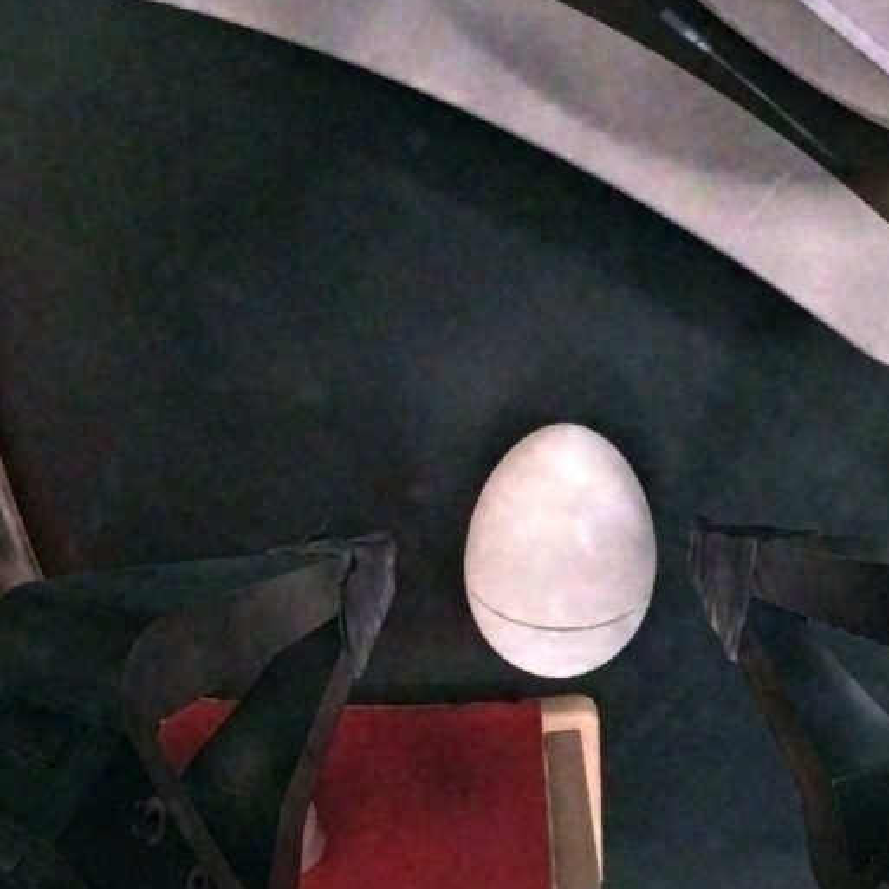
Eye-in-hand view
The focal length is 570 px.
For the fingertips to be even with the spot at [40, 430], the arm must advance 0.5 inches.
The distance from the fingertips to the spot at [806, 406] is 2.6 inches.
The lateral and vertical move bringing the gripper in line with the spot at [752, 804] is 3.8 inches to the right and 6.2 inches down.
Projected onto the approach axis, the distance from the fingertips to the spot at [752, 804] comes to 1.3 inches.
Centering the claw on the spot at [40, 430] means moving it 5.4 inches to the left and 0.7 inches up.
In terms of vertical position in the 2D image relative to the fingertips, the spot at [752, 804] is further down.
